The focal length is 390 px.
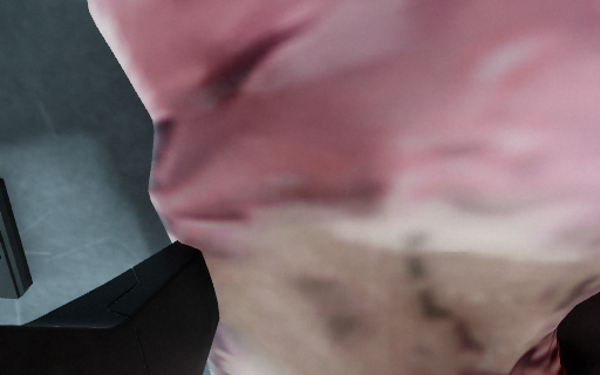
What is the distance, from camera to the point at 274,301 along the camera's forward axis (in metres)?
0.076

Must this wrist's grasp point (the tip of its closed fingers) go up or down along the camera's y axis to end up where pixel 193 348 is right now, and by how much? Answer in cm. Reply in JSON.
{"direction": "down", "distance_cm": 2.2}

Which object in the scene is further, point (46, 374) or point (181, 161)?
point (181, 161)

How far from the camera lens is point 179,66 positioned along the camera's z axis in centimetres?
6.2

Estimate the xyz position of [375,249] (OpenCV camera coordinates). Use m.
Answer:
(0.010, 0.008, 0.053)

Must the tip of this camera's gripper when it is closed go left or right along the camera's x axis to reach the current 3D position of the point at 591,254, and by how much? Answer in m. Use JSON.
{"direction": "right", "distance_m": 0.021}

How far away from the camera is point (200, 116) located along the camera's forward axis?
6.7 centimetres

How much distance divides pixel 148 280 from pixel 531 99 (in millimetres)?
66

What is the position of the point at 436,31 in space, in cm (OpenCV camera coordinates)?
(1.4, -1.6, 4.0)

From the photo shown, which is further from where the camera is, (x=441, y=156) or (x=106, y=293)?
(x=106, y=293)

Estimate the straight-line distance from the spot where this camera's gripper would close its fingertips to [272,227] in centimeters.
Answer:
5.4

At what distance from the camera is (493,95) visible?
3.8cm

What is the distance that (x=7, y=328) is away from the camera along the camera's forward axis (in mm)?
39

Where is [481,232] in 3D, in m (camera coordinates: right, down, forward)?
(0.022, 0.005, 0.048)

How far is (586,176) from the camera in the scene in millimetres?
40

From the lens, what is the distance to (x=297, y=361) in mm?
74

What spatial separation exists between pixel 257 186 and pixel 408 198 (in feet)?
0.071

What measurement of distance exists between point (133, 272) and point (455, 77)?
0.216 feet

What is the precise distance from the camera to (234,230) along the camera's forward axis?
0.218ft

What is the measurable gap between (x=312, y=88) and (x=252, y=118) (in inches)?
0.44

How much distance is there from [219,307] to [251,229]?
0.041 m

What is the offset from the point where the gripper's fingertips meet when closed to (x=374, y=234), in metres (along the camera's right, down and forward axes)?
(-0.004, -0.006, -0.059)

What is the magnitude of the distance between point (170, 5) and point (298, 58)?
1.8 cm

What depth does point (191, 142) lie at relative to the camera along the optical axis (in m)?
0.068

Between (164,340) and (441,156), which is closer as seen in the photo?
(441,156)
